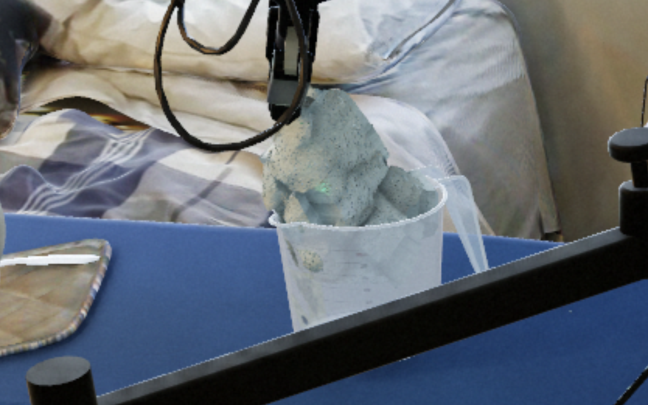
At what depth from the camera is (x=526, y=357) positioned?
2.001 metres

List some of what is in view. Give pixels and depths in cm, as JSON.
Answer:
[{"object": "clear plastic measuring jug", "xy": [350, 252], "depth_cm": 196.2}]

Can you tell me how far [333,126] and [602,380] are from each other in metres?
0.265

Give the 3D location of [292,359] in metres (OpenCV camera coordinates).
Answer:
(-0.017, 0.085, 1.488)

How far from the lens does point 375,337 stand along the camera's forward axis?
59.17 inches

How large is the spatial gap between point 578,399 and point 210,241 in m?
0.489

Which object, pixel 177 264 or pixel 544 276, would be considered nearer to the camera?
pixel 544 276

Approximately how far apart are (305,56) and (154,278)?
1.704ft

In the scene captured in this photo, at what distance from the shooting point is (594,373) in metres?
1.961

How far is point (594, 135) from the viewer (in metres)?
3.674

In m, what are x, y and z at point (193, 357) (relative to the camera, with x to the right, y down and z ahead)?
(-0.100, 0.120, 2.106)

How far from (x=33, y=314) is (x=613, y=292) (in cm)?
47.9

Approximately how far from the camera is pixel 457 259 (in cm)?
217.6

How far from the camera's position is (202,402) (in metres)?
1.475

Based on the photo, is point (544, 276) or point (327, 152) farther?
point (327, 152)

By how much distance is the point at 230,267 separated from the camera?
2256mm

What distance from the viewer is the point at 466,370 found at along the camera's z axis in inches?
78.66

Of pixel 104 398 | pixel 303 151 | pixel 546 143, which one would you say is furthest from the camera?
pixel 546 143
